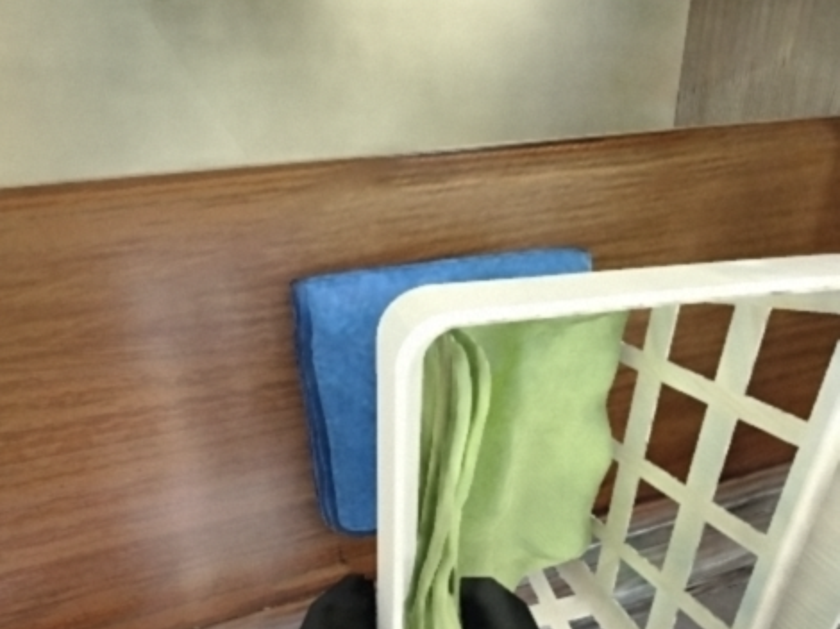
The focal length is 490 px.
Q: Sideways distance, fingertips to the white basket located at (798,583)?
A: About 9cm right.
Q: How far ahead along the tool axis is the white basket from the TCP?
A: 1cm forward.
